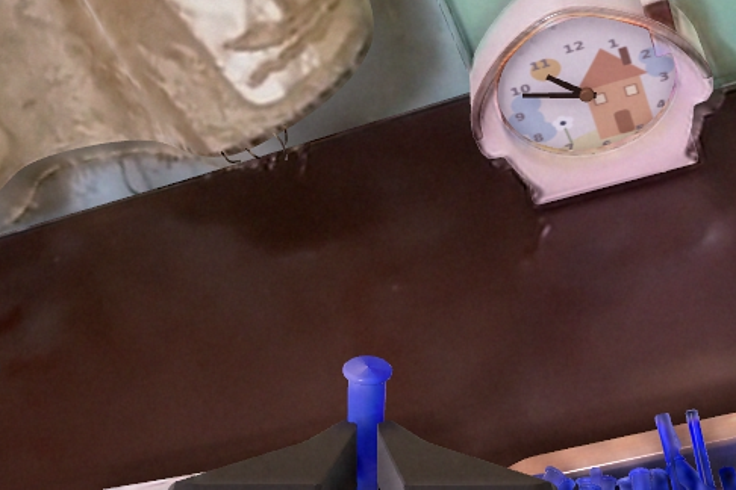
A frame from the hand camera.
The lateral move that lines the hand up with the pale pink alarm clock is 0.096 metres to the right.
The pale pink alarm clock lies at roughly 0.533 metres from the camera.
